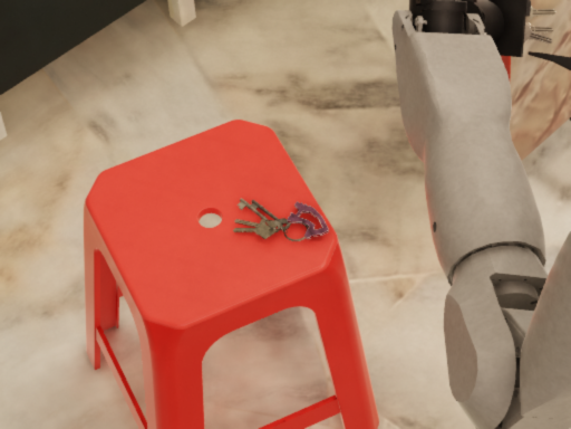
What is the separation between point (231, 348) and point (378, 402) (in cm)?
24.9

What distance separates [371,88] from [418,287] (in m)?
0.421

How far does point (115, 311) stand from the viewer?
98.63 inches

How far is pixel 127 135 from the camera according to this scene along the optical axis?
277.0cm

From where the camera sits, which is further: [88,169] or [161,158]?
[88,169]

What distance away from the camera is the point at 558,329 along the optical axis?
4.296 feet

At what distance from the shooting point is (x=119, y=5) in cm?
260.1

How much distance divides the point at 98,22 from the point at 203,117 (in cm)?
29.0

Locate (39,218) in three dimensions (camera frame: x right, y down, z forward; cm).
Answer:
(-41.1, 0.7, 267.4)

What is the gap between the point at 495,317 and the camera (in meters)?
1.433

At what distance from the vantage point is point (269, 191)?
7.017ft

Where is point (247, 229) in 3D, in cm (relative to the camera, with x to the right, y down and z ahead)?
(-5.0, 2.0, 209.6)

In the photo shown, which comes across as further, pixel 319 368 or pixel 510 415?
pixel 319 368

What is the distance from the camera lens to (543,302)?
4.354 feet

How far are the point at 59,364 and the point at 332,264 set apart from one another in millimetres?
618

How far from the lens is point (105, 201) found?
213.8 cm

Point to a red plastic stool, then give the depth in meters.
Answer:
[138, 245], 2.095 meters

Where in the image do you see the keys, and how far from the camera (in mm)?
(267, 228), 2093 mm

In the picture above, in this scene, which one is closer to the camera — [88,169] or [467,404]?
[467,404]
